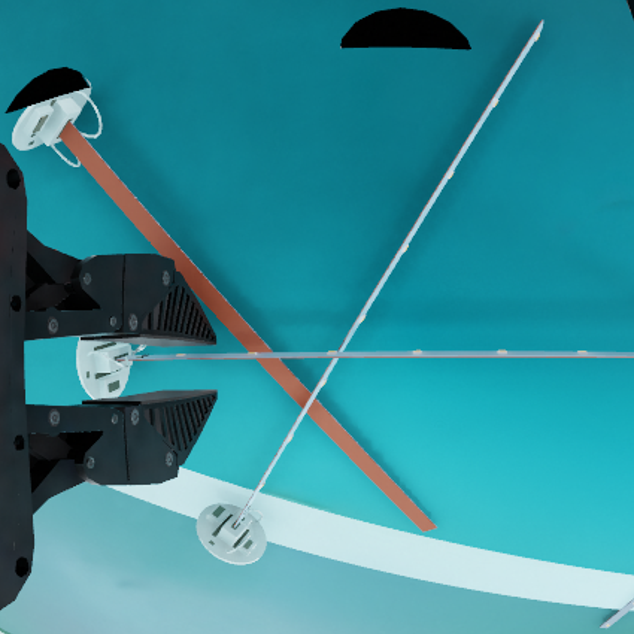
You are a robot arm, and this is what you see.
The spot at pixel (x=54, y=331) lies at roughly 10cm from the camera.
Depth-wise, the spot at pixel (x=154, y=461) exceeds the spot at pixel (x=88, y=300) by 3cm.
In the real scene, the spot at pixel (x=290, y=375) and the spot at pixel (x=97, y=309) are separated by 11cm, point to point.
